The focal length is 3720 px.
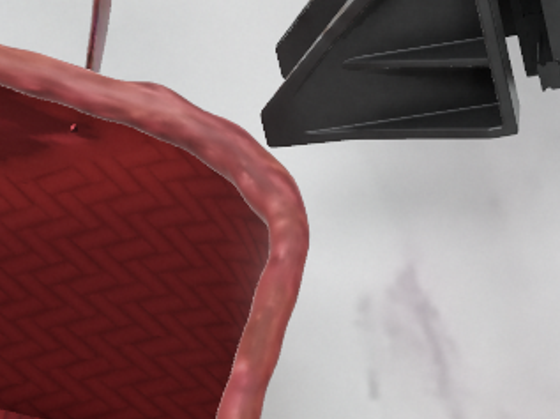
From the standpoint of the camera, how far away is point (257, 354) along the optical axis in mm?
989

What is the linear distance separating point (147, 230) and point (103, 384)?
0.085 m

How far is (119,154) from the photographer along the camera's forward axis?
3.439ft

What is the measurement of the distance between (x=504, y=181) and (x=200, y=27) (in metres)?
0.115

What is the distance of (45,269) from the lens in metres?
1.100

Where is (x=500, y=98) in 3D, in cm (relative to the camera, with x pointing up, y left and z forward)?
(3.3, -6.5, 109.2)

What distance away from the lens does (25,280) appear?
3.632 ft

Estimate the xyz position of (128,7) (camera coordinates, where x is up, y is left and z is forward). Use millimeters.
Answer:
(68, 51, 1251)

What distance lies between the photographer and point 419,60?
43.29 inches

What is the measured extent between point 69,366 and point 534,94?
8.04 inches

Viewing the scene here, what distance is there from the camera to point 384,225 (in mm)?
1214

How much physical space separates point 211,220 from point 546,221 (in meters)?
0.198

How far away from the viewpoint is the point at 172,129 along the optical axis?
1027 mm

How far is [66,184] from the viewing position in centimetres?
106.6

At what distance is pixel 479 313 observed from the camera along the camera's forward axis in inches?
47.24

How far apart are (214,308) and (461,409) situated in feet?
0.412

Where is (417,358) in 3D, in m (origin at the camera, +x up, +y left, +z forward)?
(-0.047, -0.044, 1.190)

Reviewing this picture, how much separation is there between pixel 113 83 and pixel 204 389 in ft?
0.443
